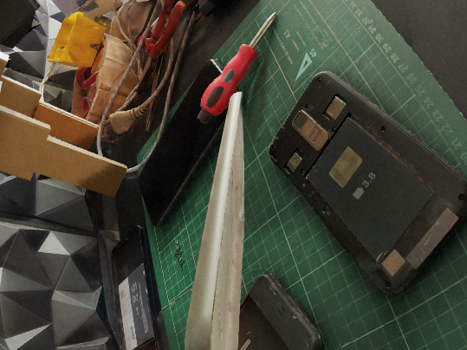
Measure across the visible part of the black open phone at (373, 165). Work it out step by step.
Actual size ≈ 7.2 cm
Edge pixels: (324, 225), (405, 128)
Apparent size = √((405 - 324)² + (225 - 128)²) = 126 px
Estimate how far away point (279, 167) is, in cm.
28.5
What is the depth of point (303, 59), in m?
0.304
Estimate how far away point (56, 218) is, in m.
0.454
